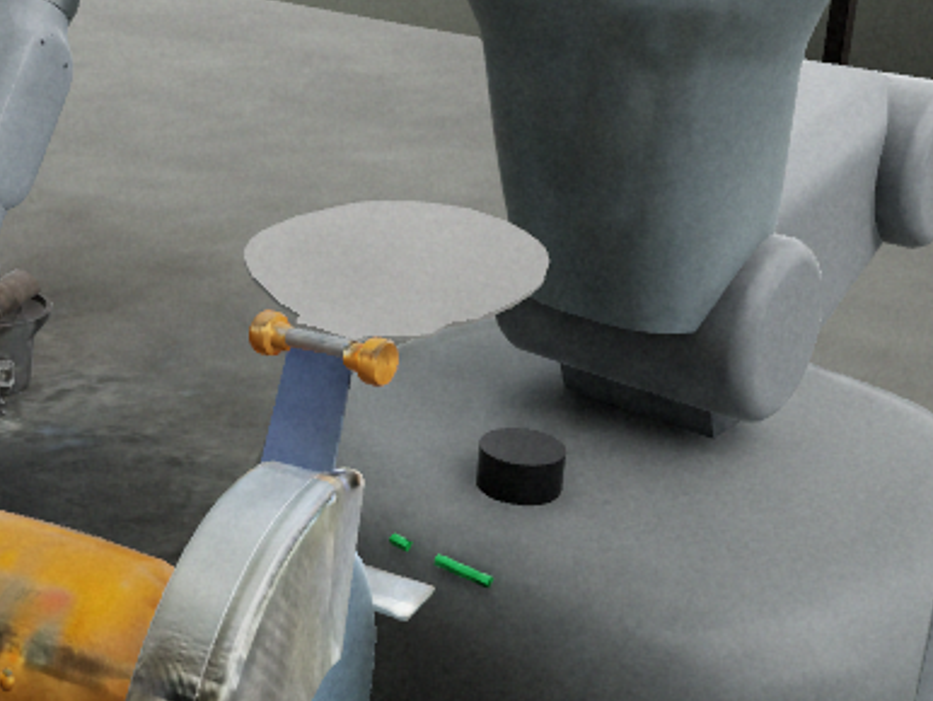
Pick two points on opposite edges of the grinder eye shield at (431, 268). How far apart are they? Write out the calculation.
True size ~ 12.8 cm
Edge pixels: (251, 277), (548, 263)
Apparent size = sqrt((548 - 251)**2 + (277 - 263)**2) = 297 px
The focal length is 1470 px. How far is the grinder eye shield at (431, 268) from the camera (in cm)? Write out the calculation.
Depth = focal length * true size / apparent size = 1470 * 12.8 / 297 = 63.4 cm
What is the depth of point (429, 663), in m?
0.962
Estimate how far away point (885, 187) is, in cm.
124.7
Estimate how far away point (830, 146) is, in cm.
118.6
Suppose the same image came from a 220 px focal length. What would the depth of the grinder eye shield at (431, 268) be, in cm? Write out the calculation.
Depth = focal length * true size / apparent size = 220 * 12.8 / 297 = 9.5 cm
